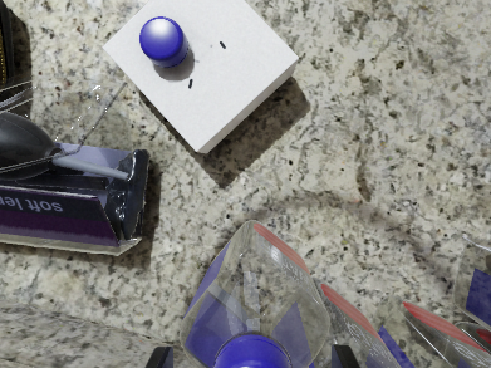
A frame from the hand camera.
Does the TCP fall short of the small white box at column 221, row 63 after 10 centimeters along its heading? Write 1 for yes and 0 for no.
1
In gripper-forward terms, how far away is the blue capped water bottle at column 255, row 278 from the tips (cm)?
3.5 centimeters.
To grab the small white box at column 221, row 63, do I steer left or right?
Left.
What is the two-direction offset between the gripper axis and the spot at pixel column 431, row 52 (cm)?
Right 14.9 centimeters, up 16.3 centimeters.
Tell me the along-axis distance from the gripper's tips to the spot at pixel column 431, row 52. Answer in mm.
175 millimeters.
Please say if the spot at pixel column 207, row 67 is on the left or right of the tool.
Left.
